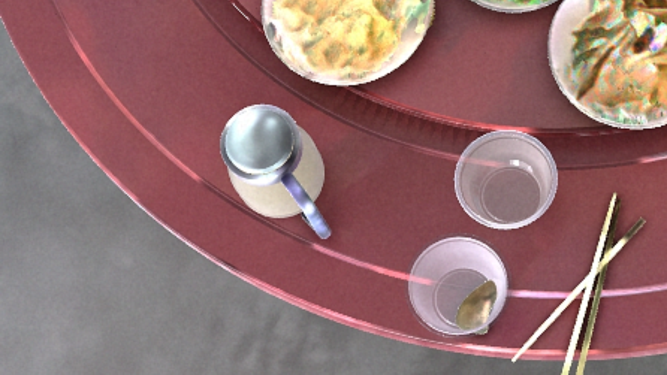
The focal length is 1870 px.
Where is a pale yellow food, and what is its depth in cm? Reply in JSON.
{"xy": [373, 36], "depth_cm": 224.6}
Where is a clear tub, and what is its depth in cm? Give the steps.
Location: (491, 188)
Edges: (454, 179), (557, 179)
Apparent size = 557 - 454 = 103 px
Real size ≈ 11.8 cm
Distance from the camera = focal length * real size / apparent size = 1870 * 11.8 / 103 = 214.2 cm
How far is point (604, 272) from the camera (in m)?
2.152
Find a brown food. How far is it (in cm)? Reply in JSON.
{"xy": [652, 56], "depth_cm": 217.4}
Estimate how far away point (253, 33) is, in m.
2.321
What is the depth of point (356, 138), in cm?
225.5
